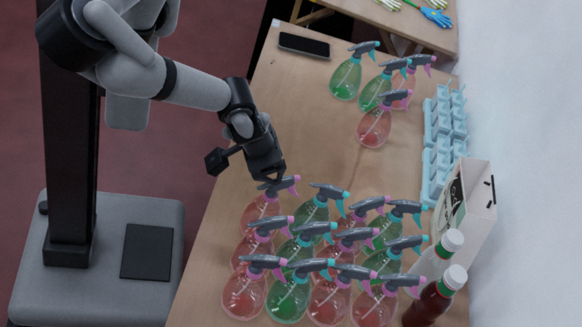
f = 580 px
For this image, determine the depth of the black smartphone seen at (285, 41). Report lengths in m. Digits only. 1.8
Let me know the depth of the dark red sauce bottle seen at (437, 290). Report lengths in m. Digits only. 1.1
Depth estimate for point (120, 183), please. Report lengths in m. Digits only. 2.2
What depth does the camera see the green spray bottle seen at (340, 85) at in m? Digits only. 1.7
